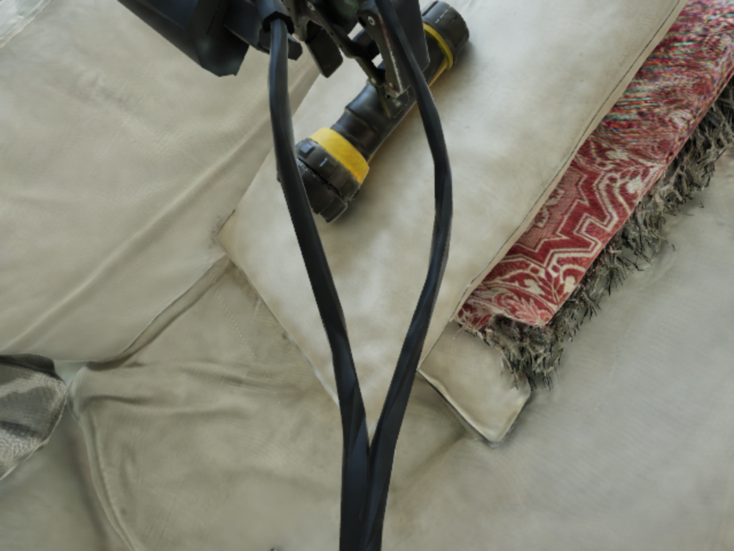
Say the depth of the spot at pixel (420,145). No need to be exact. 36 centimetres.
Say the depth of the spot at pixel (697,139). No need to be exact. 39 centimetres.
Say the depth of the spot at pixel (545,77). No need to be exact. 33 centimetres.
Say the depth of the spot at pixel (396,158). No need to be exact. 36 centimetres.
Say the depth of the spot at pixel (656,43). No need to be exact. 34 centimetres.
Say the depth of the spot at pixel (520,0). No need to be exact. 33 centimetres.
